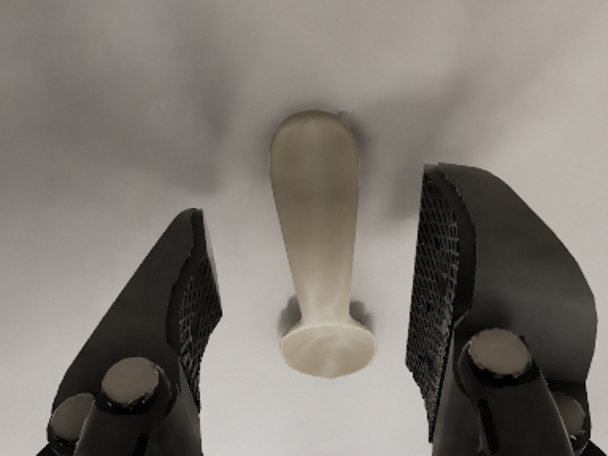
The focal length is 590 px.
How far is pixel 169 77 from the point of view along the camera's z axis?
0.358ft

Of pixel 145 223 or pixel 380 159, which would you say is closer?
pixel 380 159

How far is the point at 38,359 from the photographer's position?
25.8cm

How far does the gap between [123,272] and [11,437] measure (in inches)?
11.57

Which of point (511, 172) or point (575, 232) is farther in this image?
point (575, 232)

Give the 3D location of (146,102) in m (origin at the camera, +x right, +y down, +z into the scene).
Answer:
(-0.031, -0.025, 0.115)

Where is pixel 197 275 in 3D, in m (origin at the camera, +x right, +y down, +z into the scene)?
(-0.020, 0.009, 0.112)

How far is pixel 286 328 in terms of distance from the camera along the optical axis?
0.23 metres

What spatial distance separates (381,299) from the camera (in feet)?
0.68

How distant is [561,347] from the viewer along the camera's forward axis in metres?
0.09

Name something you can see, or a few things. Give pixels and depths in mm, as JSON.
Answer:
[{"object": "cream spoon", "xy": [313, 142], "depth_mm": 121}]

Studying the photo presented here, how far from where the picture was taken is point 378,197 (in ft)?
0.49

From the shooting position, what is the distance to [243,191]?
0.474ft

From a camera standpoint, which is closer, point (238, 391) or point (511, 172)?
point (511, 172)

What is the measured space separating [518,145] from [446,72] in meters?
0.03

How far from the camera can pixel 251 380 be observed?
29.5cm

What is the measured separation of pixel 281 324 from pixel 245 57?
0.14 meters

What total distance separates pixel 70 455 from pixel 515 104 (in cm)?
10.2
